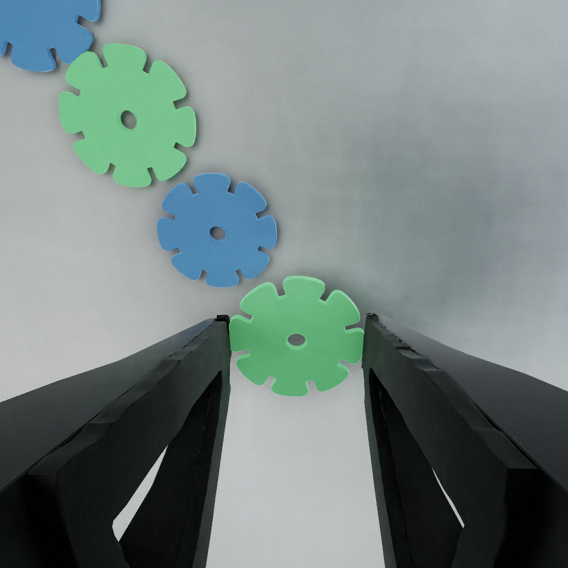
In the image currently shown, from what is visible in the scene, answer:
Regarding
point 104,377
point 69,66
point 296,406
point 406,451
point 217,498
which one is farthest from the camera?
point 217,498

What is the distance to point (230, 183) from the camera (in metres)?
0.112

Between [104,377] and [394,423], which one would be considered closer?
[104,377]

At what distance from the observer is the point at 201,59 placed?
99mm

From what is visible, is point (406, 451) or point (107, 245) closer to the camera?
point (406, 451)

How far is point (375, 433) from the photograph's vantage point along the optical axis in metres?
0.082

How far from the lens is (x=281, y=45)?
0.097m

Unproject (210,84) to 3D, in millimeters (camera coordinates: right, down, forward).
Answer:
(-18, -49, 101)

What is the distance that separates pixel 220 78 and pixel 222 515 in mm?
162

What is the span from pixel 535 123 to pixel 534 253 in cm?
3.7

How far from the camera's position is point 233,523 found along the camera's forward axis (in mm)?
173

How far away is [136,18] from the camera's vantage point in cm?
9.6

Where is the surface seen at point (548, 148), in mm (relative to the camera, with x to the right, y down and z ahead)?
(70, -36, 105)

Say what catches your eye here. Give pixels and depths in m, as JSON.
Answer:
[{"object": "green snowflake block", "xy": [264, 357], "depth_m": 0.101}]

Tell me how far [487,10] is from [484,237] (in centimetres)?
5.6

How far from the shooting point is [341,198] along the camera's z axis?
0.112 metres

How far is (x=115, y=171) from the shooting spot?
109mm

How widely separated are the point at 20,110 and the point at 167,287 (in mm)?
58
